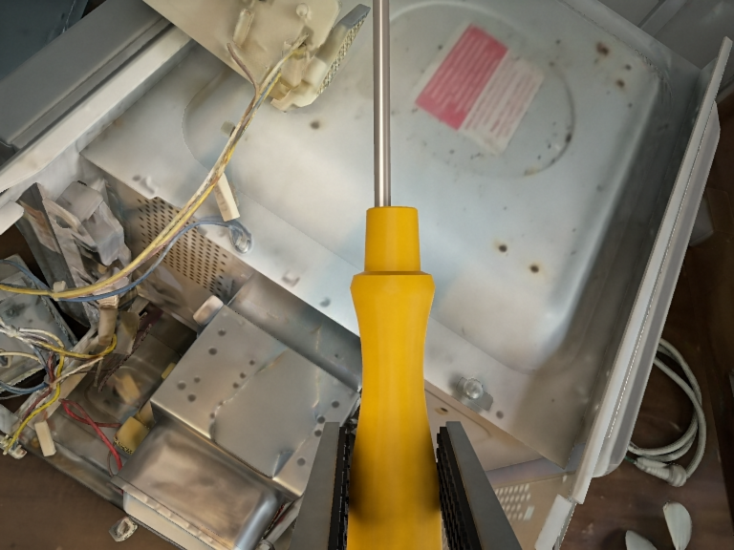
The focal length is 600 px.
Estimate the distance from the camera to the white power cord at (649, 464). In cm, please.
Approx. 62.1 cm
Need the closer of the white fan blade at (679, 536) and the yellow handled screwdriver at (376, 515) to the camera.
The yellow handled screwdriver
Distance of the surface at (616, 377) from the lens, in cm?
Approx. 30.8 cm
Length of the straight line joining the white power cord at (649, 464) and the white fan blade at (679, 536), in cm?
Approx. 7.0 cm
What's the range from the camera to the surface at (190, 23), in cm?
Approx. 30.5 cm
